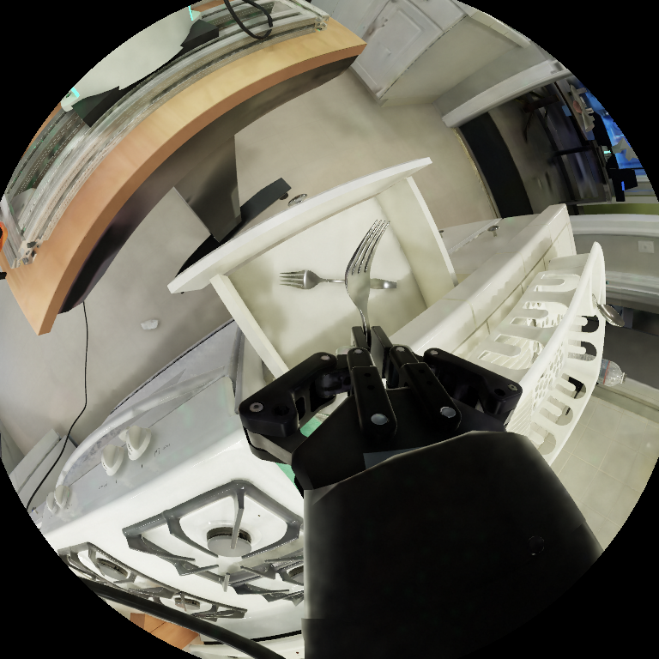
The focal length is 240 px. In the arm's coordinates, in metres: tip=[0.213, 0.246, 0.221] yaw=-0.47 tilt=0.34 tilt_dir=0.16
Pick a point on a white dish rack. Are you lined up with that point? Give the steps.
White dish rack: at (565, 285)
Spot straight below the gripper: (304, 308)
Offset right in the picture ≈ 0.364 m
Offset up in the picture ≈ 0.055 m
Picture right, in the arm's axes = (cos(yaw), sin(yaw)) = (cos(-0.47), sin(-0.47)) = (0.892, -0.453)
Picture up, in the arm's axes = (-sin(yaw), cos(yaw)) = (0.453, 0.892)
Move = offset right × picture right + offset up × picture up = 0.364 × (0.892, -0.453) + 0.055 × (0.453, 0.892) = (0.350, -0.116) m
Target = tip + move = (0.213, 0.246) + (0.350, -0.116) = (0.563, 0.130) m
Distance to move = √(0.350² + (-0.116)²) = 0.369 m
Lined up (within 0.02 m)? 0.369 ≥ 0.02, so no
